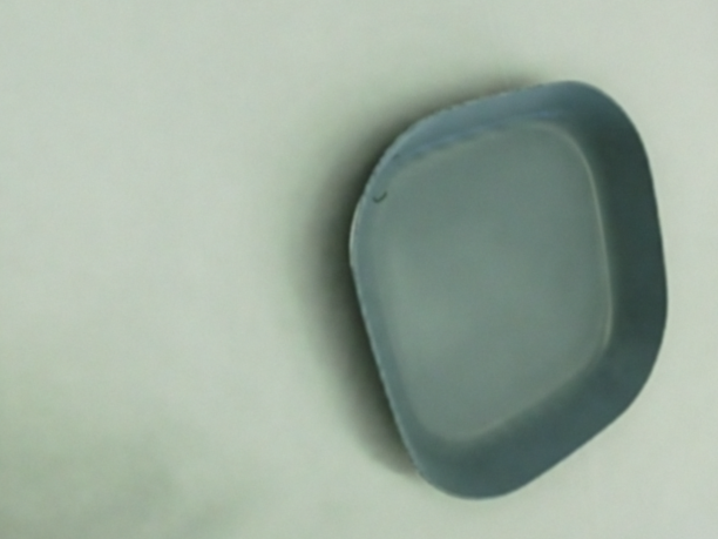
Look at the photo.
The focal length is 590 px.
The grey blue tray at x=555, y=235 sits 0.214 m from the camera.
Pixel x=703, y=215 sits 0.264 m from the camera.
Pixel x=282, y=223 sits 0.171 m from the camera.
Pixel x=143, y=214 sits 0.153 m from the camera.
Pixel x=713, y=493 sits 0.310 m from the camera.
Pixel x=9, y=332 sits 0.140 m from the camera.
